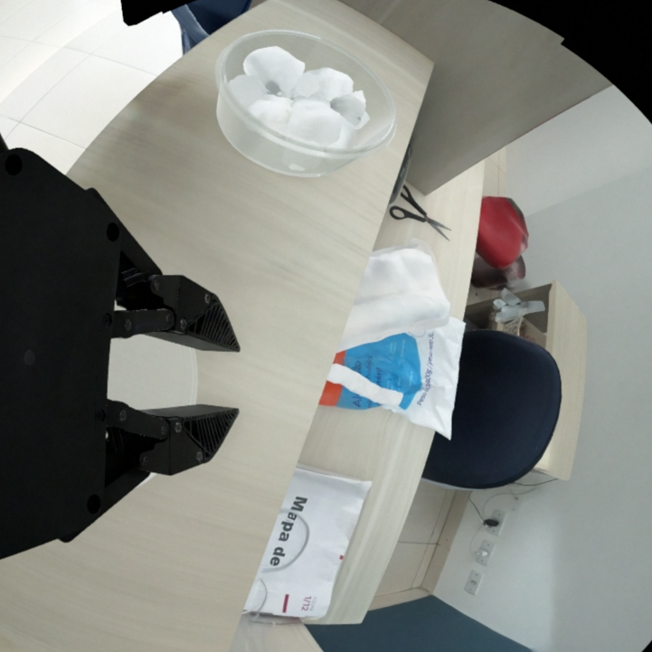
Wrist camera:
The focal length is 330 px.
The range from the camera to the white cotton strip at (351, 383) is 49.0 centimetres.
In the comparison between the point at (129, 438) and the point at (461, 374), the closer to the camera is the point at (129, 438).
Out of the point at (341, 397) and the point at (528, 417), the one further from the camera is the point at (528, 417).
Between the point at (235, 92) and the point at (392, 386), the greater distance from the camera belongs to the point at (392, 386).
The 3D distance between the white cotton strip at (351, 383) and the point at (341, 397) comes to 3.0 centimetres.
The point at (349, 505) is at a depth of 45.5 centimetres.
